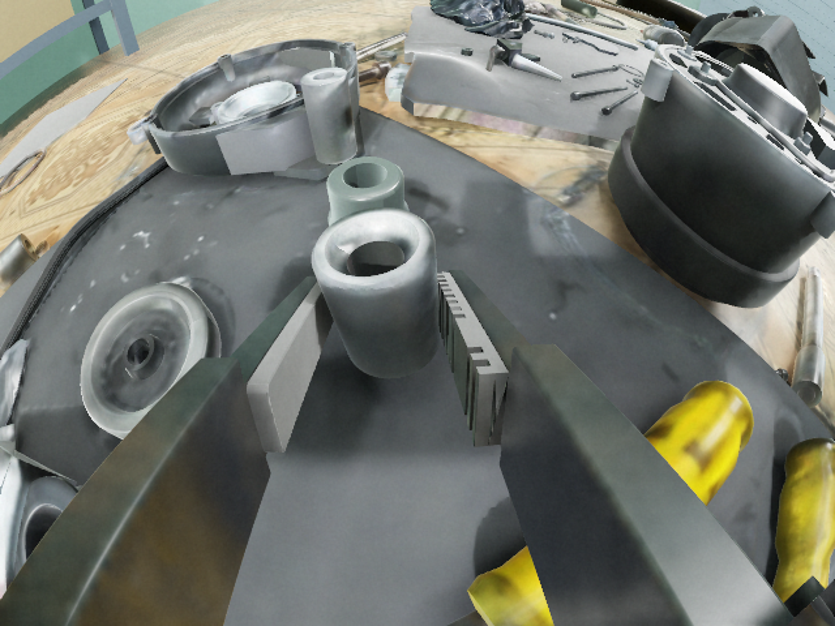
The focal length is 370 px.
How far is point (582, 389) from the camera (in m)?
0.034
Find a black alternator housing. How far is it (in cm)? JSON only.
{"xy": [724, 166], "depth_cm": 9.9}
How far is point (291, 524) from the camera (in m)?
0.092
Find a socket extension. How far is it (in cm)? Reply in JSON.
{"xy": [810, 364], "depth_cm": 11.4}
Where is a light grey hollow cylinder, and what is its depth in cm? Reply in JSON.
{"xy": [360, 281], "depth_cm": 7.0}
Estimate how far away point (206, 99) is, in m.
0.217
